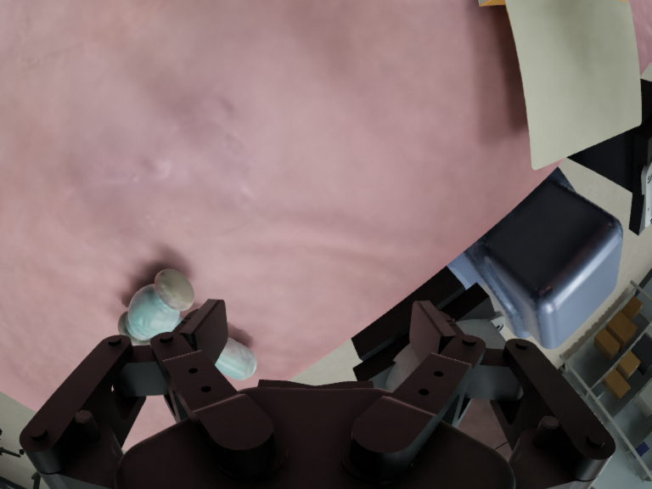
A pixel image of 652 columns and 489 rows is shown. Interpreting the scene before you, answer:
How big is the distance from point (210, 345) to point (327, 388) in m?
0.061

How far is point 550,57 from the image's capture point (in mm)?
169

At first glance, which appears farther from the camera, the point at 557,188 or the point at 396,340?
the point at 557,188

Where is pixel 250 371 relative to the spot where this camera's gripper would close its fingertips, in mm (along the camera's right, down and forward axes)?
(-63, 78, 114)

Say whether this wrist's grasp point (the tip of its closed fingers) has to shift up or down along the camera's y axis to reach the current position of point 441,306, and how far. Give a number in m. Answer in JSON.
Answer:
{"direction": "down", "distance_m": 0.033}

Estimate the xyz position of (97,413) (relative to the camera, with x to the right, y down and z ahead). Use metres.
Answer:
(-0.061, 0.045, 0.062)

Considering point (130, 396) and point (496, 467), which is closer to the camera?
point (496, 467)

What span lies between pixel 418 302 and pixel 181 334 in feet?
0.318

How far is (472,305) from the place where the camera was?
311 millimetres

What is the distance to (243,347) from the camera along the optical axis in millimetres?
266

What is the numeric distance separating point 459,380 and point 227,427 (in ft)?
0.176

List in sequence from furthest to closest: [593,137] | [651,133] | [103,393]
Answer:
[651,133]
[593,137]
[103,393]

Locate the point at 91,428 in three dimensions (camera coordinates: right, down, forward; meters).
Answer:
(-0.056, 0.044, 0.053)

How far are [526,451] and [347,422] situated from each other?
0.147ft

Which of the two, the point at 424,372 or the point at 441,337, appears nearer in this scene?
the point at 424,372

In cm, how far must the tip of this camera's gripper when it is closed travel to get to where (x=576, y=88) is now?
26.3

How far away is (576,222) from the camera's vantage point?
1.275 feet

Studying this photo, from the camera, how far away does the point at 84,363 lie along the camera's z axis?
0.242ft

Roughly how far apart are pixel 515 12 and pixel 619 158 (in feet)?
1.301

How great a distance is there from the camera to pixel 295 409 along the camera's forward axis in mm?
69

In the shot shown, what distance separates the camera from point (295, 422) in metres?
0.064

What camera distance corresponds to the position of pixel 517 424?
0.240ft

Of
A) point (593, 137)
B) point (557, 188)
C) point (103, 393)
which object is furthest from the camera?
point (557, 188)

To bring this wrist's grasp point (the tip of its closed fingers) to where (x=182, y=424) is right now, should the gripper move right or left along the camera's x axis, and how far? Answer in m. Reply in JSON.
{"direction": "left", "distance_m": 0.029}

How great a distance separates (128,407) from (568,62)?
0.334 m

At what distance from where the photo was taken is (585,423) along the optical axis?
0.165 ft

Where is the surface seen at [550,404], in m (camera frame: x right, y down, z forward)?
(0.057, 0.040, 0.060)
